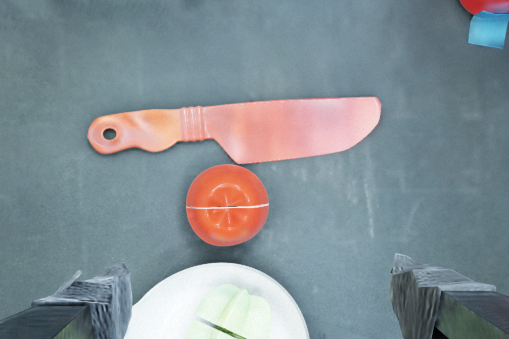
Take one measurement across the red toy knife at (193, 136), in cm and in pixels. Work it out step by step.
Physical span ≈ 19.5 cm
Edges: (90, 144), (377, 123)
Apparent span = sqrt((377 - 90)^2 + (144 - 123)^2) = 288 px
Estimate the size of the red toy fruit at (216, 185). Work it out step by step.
Physical span ≈ 4.6 cm
Edges: (190, 186), (263, 184)
Apparent span = sqrt((263 - 190)^2 + (186 - 184)^2) = 73 px
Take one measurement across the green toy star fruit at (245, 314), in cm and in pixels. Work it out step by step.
Physical span ≈ 4.6 cm
Edges: (204, 298), (270, 324)
Apparent span = sqrt((270 - 204)^2 + (324 - 298)^2) = 71 px
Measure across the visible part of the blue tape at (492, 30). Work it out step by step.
Physical span ≈ 2.3 cm
Edges: (489, 46), (495, 13)
Apparent span = sqrt((495 - 489)^2 + (46 - 13)^2) = 34 px
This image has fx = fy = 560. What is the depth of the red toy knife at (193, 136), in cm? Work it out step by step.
Depth = focal length * physical span / apparent span = 560 * 19.5 / 288 = 37.9 cm
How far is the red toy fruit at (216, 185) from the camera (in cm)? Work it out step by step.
Depth = focal length * physical span / apparent span = 560 * 4.6 / 73 = 35.3 cm
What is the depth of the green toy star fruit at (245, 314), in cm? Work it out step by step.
Depth = focal length * physical span / apparent span = 560 * 4.6 / 71 = 36.3 cm
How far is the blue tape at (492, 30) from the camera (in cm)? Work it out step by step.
Depth = focal length * physical span / apparent span = 560 * 2.3 / 34 = 37.9 cm
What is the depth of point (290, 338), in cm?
37.6
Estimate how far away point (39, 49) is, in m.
0.38
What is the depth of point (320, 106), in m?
0.38
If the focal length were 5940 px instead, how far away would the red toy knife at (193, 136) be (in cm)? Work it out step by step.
Depth = focal length * physical span / apparent span = 5940 * 19.5 / 288 = 402.2 cm
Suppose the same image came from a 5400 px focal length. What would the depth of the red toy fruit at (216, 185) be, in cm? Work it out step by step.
Depth = focal length * physical span / apparent span = 5400 * 4.6 / 73 = 340.3 cm
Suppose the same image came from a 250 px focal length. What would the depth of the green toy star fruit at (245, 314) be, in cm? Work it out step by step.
Depth = focal length * physical span / apparent span = 250 * 4.6 / 71 = 16.2 cm
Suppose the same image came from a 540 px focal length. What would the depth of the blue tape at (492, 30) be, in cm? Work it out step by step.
Depth = focal length * physical span / apparent span = 540 * 2.3 / 34 = 36.5 cm
